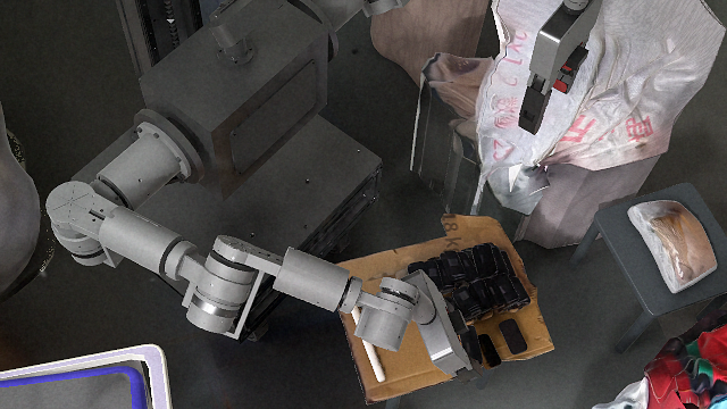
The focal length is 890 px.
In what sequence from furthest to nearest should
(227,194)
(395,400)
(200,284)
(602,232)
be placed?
(602,232) → (395,400) → (227,194) → (200,284)

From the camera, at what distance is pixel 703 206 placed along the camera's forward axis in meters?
2.24

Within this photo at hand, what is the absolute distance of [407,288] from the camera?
1.44m

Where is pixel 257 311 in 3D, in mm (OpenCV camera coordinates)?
(-244, 247, 2051)

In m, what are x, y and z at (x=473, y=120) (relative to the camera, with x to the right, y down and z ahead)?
(0.264, -0.201, 2.148)

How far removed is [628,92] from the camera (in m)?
1.96

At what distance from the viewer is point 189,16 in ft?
5.88

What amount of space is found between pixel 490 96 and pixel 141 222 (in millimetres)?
922

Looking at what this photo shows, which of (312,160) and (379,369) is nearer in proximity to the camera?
(379,369)

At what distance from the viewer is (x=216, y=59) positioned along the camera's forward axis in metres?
1.64

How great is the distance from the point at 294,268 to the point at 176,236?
0.21 metres

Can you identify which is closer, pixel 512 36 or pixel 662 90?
pixel 512 36

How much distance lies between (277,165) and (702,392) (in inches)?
40.83

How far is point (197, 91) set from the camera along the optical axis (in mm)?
1604

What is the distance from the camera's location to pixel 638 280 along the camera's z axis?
6.973 ft

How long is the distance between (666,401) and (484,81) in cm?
79.7

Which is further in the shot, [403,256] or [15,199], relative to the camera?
[15,199]

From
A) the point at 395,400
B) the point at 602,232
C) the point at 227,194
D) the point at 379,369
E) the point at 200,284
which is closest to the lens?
the point at 200,284

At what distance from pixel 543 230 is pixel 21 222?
1343 millimetres

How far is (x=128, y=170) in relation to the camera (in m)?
1.57

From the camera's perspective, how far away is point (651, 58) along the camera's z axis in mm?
1924

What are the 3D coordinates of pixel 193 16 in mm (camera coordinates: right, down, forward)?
(-339, -376, 1784)

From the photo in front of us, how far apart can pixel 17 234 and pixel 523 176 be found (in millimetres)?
1255
